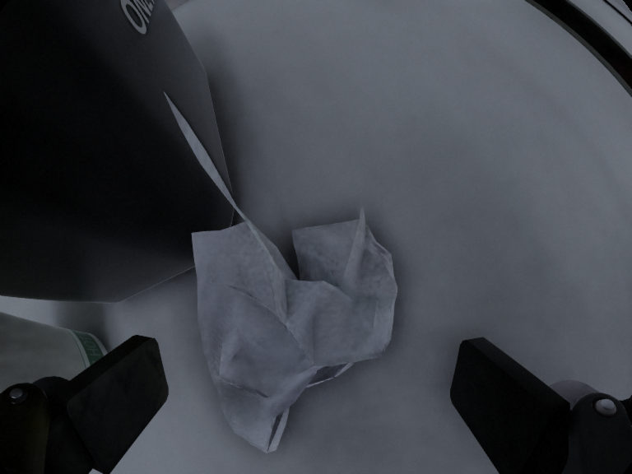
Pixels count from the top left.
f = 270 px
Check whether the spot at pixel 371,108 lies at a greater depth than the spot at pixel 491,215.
yes
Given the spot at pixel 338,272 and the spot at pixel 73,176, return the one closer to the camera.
The spot at pixel 73,176 is nearer.
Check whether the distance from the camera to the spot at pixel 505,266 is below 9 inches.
yes
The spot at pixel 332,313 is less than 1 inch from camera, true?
no
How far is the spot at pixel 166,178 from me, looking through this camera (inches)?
Around 2.7 inches.
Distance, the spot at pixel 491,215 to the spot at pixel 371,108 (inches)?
About 3.2 inches.
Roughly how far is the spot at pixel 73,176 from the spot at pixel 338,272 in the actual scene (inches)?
Around 3.2 inches.
